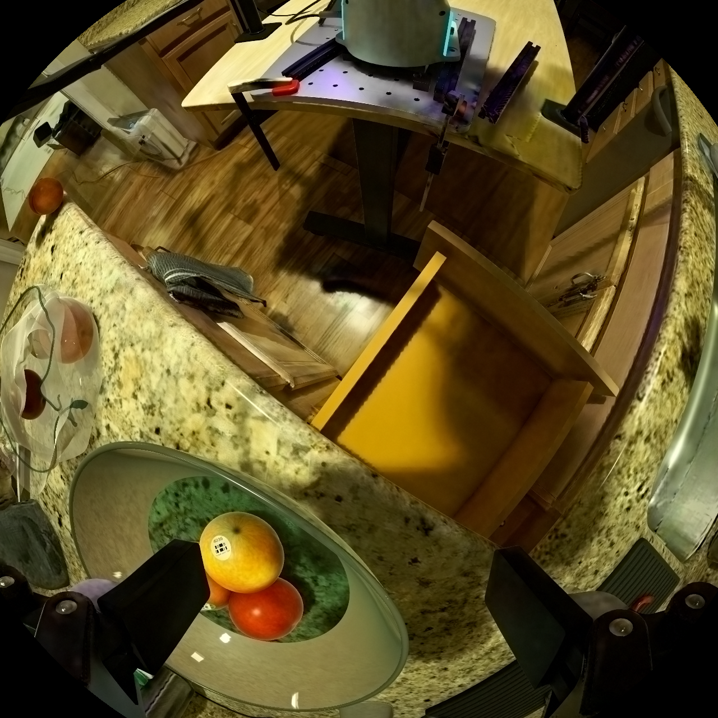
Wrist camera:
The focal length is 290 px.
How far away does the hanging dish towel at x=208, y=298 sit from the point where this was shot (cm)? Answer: 41.4 cm from the camera.
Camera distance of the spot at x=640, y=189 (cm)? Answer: Roughly 41.2 cm from the viewpoint.
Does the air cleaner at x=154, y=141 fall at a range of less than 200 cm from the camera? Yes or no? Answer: yes
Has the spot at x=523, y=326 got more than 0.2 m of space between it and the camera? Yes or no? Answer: yes
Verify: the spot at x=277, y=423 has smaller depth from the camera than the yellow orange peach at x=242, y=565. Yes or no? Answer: no
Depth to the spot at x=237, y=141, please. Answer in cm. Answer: 118.7 cm from the camera.
